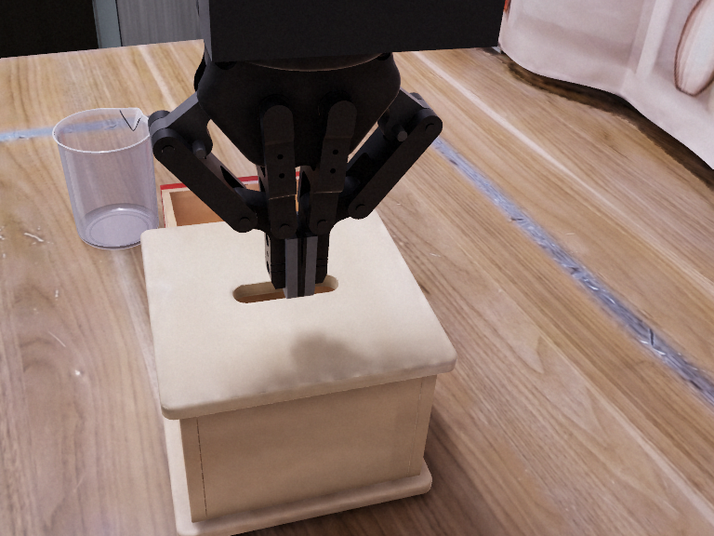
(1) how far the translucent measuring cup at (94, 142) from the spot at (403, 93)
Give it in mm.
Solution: It comes to 390 millimetres.
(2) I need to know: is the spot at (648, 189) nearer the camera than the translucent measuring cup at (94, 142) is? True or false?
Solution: false
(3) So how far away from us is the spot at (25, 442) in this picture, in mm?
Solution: Approximately 467 millimetres.
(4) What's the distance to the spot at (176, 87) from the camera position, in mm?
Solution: Approximately 887 millimetres.
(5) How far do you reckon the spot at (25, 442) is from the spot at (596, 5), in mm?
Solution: Roughly 723 millimetres in a straight line.
